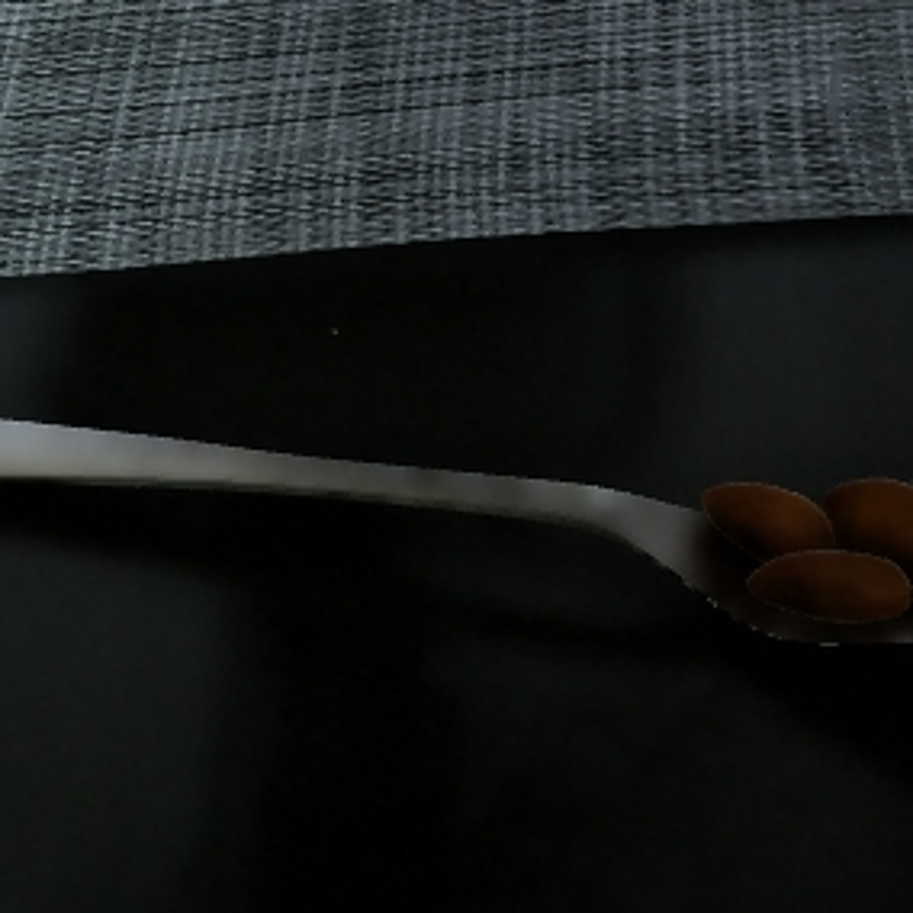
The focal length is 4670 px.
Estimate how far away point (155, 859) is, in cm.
49.1
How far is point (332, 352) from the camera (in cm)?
57.9
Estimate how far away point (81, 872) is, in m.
0.49
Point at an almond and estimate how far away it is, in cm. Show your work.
Position in the image: (769, 525)
Endpoints: (710, 522), (829, 522)
Size in pixels = 829 − 710 = 119 px
Physical size ≈ 1.3 cm
Depth = focal length × physical size / size in pixels = 4670 × 1.3 / 119 = 51.0 cm
